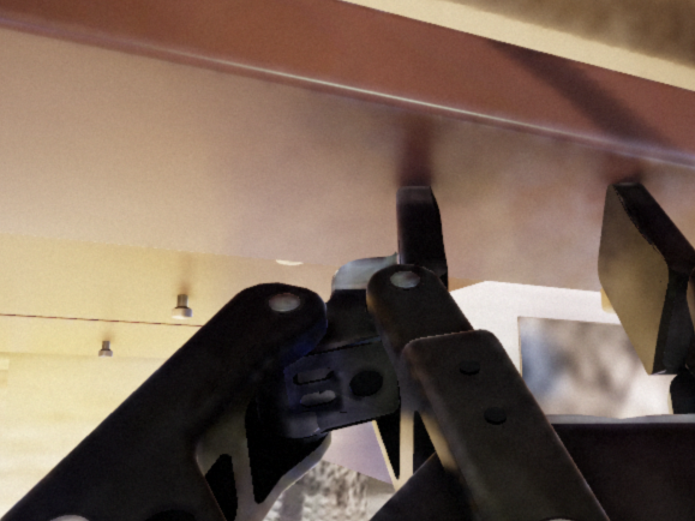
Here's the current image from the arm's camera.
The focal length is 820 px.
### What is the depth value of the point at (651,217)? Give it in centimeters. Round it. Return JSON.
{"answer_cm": 15}

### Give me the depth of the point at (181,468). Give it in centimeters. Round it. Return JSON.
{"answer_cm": 9}

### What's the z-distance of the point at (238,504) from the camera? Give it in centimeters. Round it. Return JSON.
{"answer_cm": 11}

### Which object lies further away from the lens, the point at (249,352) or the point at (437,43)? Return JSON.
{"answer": "point at (437,43)"}

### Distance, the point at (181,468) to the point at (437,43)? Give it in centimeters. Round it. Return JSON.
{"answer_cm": 8}

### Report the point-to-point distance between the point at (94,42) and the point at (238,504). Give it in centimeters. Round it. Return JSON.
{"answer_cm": 6}

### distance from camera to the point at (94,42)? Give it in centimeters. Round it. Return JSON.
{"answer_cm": 11}

